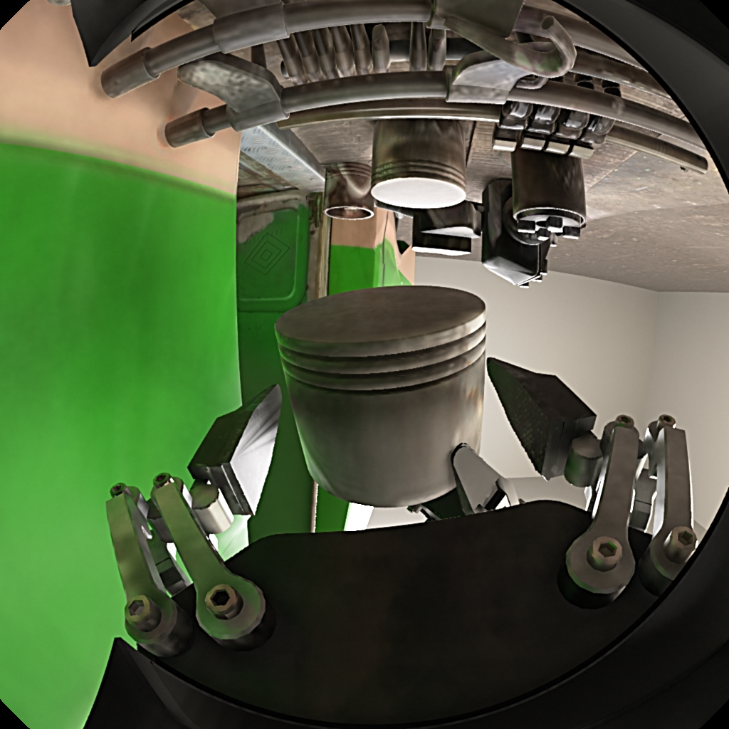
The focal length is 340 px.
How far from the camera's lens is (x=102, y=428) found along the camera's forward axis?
0.127m

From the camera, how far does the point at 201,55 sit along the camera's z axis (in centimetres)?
8.4

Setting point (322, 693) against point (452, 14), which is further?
point (452, 14)

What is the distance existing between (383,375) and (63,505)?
0.150 metres

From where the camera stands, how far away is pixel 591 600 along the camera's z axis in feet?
0.100

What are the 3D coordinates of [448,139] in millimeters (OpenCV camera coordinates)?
(62, -167, 209)

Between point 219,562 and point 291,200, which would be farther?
point 291,200

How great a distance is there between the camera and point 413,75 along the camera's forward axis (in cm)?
11.2

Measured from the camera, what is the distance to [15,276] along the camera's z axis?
0.075 m

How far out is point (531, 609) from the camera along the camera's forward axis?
0.116 ft

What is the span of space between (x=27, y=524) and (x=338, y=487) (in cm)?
13.5

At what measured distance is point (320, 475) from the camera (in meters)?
0.121

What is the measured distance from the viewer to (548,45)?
76mm

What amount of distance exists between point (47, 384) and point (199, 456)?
8.6 cm

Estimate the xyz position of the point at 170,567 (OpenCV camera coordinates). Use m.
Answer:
(-0.049, 0.051, 0.066)

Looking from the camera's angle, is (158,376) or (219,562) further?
(158,376)

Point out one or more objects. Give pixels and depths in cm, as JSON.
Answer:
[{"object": "piston", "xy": [379, 347], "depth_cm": 8.8}, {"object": "shift fork rod", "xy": [242, 87], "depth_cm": 10.9}]

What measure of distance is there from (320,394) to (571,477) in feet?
0.245
